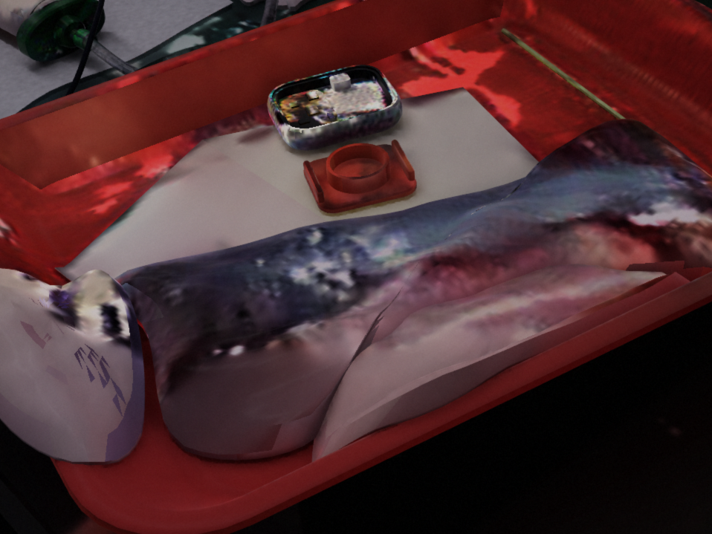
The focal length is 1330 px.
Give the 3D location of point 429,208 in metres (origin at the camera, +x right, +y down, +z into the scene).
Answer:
(0.024, -0.019, 0.433)

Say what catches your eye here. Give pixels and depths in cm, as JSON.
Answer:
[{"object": "crumpled plastic packaging", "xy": [266, 317], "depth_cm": 40.0}]

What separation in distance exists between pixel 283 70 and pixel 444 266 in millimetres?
145

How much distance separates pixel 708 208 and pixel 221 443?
17.0 cm

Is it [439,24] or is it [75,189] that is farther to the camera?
[439,24]

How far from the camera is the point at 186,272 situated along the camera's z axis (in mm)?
420

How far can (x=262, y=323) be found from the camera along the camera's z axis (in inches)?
15.72

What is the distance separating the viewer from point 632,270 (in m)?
0.405

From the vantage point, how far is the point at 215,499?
13.94 inches

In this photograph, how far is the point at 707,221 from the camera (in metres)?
0.415

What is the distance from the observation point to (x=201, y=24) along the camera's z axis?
0.714 metres

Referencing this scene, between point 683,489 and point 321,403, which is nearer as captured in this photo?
point 321,403

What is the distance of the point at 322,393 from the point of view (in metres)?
0.374

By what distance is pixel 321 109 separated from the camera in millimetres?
492

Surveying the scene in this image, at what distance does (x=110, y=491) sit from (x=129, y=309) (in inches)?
3.34

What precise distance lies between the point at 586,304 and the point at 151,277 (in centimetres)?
13.6

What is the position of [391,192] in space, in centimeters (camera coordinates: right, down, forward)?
(1.2, -2.5, 45.5)

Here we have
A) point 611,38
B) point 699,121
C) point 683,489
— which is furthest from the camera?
point 611,38
